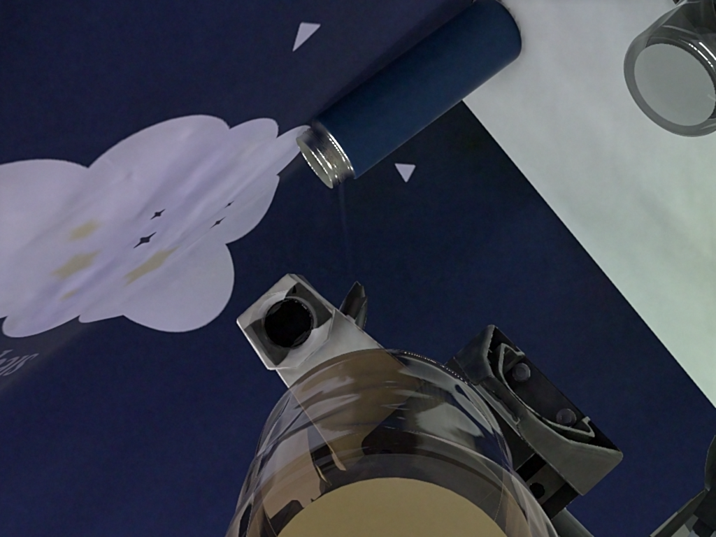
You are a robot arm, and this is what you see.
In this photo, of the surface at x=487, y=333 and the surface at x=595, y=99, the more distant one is the surface at x=595, y=99.
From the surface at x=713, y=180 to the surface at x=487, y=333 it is 33.4 centimetres.
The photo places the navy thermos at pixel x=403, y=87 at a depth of 50.4 centimetres.
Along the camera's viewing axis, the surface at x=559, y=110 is 55.2 centimetres out.
